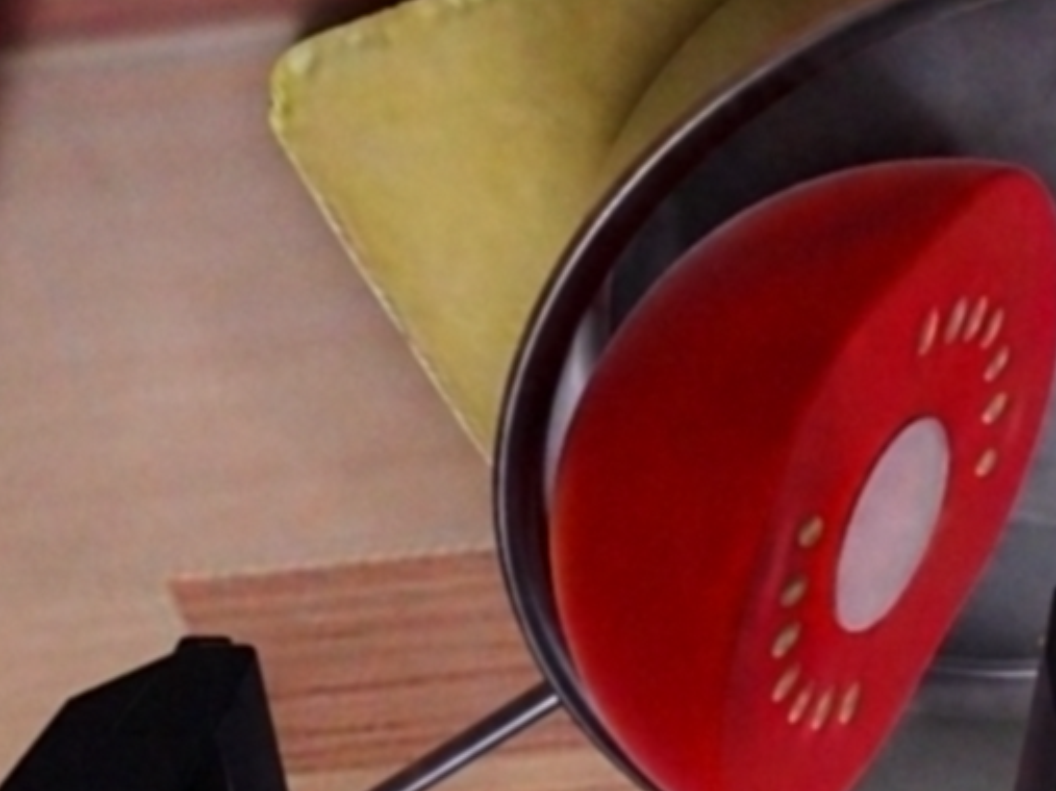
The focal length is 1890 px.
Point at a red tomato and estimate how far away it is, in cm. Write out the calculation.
Pixel: (830, 533)
Opposite edges: (625, 753), (966, 158)
Size in pixels = √((966 − 625)² + (753 − 158)²) = 686 px
Physical size ≈ 5.1 cm
Distance from the camera = focal length × physical size ÷ size in pixels = 1890 × 5.1 ÷ 686 = 14.1 cm
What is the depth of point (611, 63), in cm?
15.7
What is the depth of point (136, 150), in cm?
16.9
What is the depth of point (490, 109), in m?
0.160
